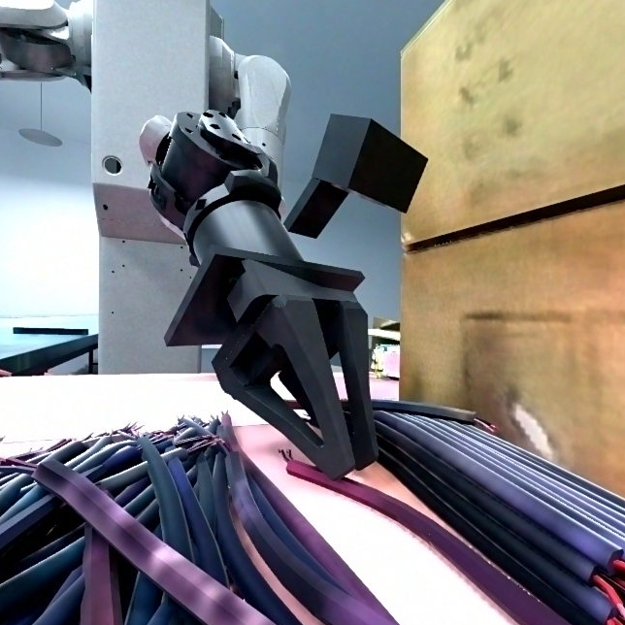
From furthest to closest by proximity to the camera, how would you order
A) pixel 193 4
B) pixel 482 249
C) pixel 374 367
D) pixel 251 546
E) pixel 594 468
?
1. pixel 193 4
2. pixel 374 367
3. pixel 482 249
4. pixel 594 468
5. pixel 251 546

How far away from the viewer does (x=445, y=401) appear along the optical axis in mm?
211

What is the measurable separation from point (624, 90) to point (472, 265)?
8.7 cm

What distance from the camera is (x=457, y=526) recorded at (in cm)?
11.9

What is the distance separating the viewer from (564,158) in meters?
0.14

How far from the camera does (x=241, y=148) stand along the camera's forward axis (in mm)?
229

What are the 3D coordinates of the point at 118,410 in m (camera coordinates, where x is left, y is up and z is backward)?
(0.156, -0.079, -0.280)

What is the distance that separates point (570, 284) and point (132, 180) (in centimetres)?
67.0

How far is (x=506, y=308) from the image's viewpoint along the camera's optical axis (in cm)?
17.2

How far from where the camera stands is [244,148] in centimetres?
22.9

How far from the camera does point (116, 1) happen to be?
61.9cm

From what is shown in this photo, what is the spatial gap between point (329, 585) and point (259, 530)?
3.0cm

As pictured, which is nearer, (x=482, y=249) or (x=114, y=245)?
(x=482, y=249)

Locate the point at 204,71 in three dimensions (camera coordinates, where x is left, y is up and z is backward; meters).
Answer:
(0.196, 0.434, -0.667)

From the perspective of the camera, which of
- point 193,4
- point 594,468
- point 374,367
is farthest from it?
point 193,4

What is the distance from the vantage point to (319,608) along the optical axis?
0.07m

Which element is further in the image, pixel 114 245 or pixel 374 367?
pixel 114 245

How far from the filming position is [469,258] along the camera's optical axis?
19.5cm

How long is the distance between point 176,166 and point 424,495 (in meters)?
0.24

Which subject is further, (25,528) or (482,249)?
(482,249)

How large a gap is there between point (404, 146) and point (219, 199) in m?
0.11

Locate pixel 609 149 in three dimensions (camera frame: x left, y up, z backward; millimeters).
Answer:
(-108, 59, -130)

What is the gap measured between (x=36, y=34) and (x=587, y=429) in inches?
37.93
